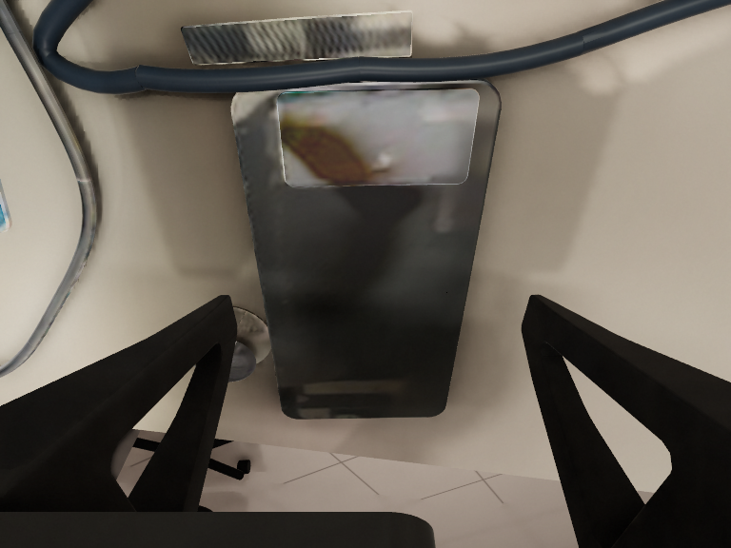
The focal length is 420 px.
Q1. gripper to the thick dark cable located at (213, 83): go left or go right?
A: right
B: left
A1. B

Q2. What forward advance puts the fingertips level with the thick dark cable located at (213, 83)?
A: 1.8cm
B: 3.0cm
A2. A

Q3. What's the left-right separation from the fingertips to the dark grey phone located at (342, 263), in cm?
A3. 1.2cm to the left

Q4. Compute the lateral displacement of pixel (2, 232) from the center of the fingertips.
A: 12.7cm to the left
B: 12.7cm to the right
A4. A

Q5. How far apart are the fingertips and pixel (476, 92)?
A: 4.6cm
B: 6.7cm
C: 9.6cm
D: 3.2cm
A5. B

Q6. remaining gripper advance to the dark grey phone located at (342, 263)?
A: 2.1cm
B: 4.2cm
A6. A

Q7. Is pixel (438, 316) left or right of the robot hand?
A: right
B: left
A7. A

